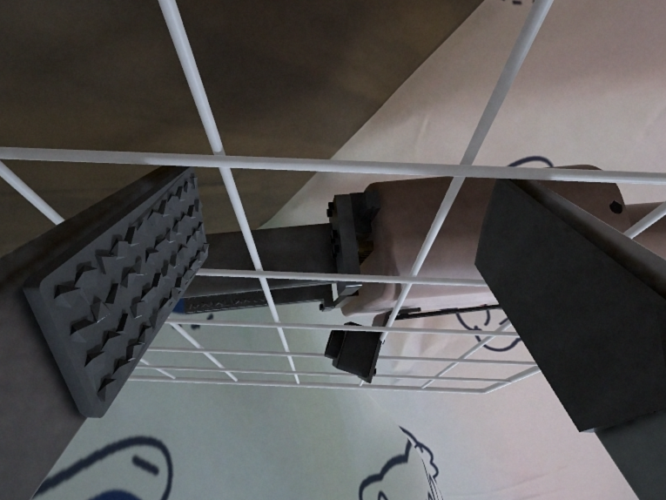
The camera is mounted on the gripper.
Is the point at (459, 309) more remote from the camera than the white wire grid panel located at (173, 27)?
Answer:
Yes.
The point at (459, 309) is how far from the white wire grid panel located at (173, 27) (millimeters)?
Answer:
That's roughly 200 mm.
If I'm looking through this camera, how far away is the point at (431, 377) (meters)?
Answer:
About 0.241 m from the camera.
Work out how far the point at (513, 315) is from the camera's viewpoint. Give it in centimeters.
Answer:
Approximately 7.4 cm.
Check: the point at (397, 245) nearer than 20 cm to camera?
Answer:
Yes.
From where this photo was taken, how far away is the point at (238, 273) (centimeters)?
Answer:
11.2 cm, roughly.
